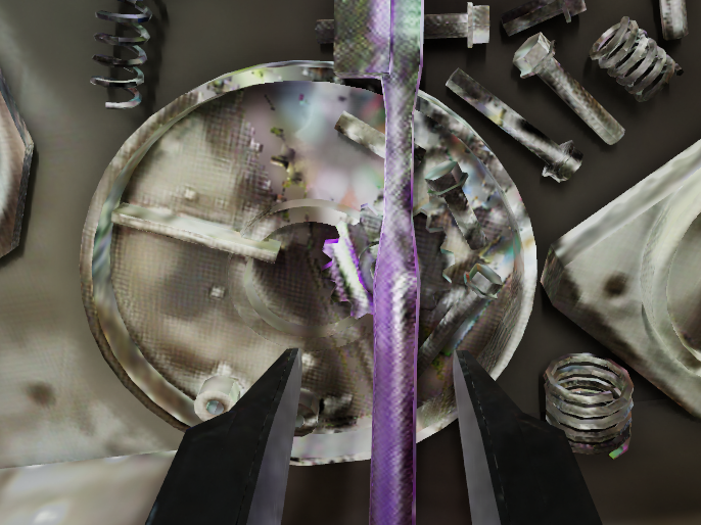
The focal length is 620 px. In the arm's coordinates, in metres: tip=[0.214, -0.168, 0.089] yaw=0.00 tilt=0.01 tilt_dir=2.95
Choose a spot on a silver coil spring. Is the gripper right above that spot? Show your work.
Silver coil spring: at (588, 397)
Going straight down, the gripper lands at: (378, 336)
Gap right in the image ≈ 0.053 m
Gap up in the image ≈ -0.026 m
Image right, in the arm's axes = (cos(yaw), sin(yaw)) = (cos(0.00), sin(0.00)) = (1.000, 0.000)
Image up, in the arm's axes = (-sin(yaw), cos(yaw)) = (0.000, 1.000)
Move = gap right × image right + gap up × image up = 0.053 × (1.000, 0.000) + (-0.026) × (0.000, 1.000) = (0.053, -0.026) m
New position = tip + move = (0.214, -0.168) + (0.053, -0.026) = (0.267, -0.194) m
Distance to move = √(0.053² + (-0.026)²) = 0.059 m
Lined up (within 0.02 m)? 0.059 ≥ 0.02, so no
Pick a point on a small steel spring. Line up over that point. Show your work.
Small steel spring: at (125, 42)
Going straight down, the gripper lands at: (378, 336)
Gap right in the image ≈ -0.056 m
Gap up in the image ≈ 0.059 m
Image right, in the arm's axes = (cos(yaw), sin(yaw)) = (cos(0.00), sin(0.00)) = (1.000, 0.000)
Image up, in the arm's axes = (-sin(yaw), cos(yaw)) = (0.000, 1.000)
Move = gap right × image right + gap up × image up = -0.056 × (1.000, 0.000) + 0.059 × (0.000, 1.000) = (-0.056, 0.059) m
New position = tip + move = (0.214, -0.168) + (-0.056, 0.059) = (0.158, -0.109) m
Distance to move = √((-0.056)² + 0.059²) = 0.081 m
Lined up before the move (within 0.02 m)? 0.081 ≥ 0.02, so no
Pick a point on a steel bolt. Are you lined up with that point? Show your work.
Steel bolt: at (477, 29)
Going straight down, the gripper lands at: (378, 336)
Gap right in the image ≈ 0.021 m
Gap up in the image ≈ 0.062 m
Image right, in the arm's axes = (cos(yaw), sin(yaw)) = (cos(0.00), sin(0.00)) = (1.000, 0.000)
Image up, in the arm's axes = (-sin(yaw), cos(yaw)) = (0.000, 1.000)
Move = gap right × image right + gap up × image up = 0.021 × (1.000, 0.000) + 0.062 × (0.000, 1.000) = (0.021, 0.062) m
New position = tip + move = (0.214, -0.168) + (0.021, 0.062) = (0.235, -0.106) m
Distance to move = √(0.021² + 0.062²) = 0.065 m
Lined up (within 0.02 m)? 0.065 ≥ 0.02, so no
